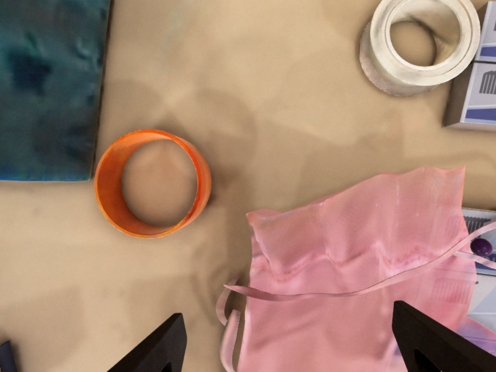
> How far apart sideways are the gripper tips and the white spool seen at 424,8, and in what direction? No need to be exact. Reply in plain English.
Looks like 8 centimeters right.
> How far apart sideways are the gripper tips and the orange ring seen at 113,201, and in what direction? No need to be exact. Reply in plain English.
Looks like 9 centimeters left.
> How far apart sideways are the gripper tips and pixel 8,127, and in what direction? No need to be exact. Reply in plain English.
Looks like 11 centimeters left.
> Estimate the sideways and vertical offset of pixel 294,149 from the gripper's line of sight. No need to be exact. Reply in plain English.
That's 1 centimeter right and 5 centimeters up.
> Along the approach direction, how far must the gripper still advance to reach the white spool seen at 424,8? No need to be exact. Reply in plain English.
About 8 centimeters, forward only.
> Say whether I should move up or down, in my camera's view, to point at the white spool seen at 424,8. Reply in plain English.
Should be up.
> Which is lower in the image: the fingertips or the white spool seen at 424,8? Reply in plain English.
The fingertips are lower in the image.
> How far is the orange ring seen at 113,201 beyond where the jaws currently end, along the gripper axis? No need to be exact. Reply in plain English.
The orange ring seen at 113,201: 5 centimeters.
